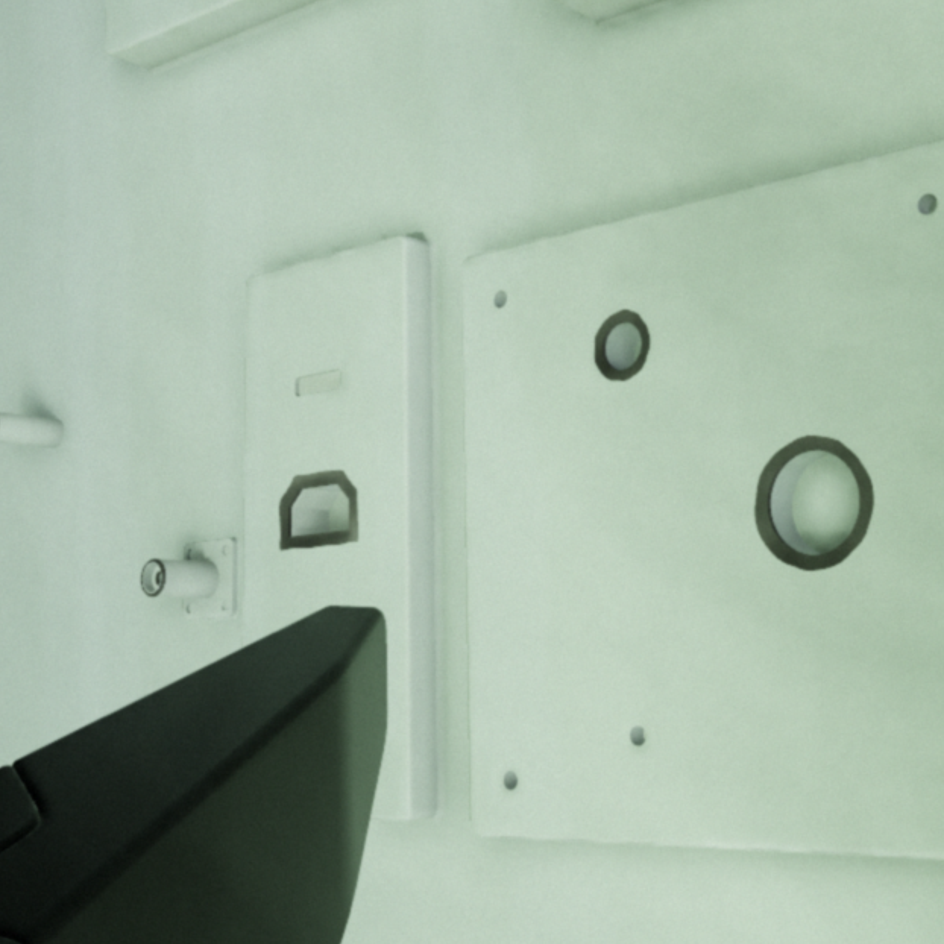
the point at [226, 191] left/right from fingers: Left: 4 in.
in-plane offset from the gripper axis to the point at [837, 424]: Right: 1 in; down: 1 in.
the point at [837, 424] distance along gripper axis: 5 in.
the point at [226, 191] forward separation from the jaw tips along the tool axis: 10 in.
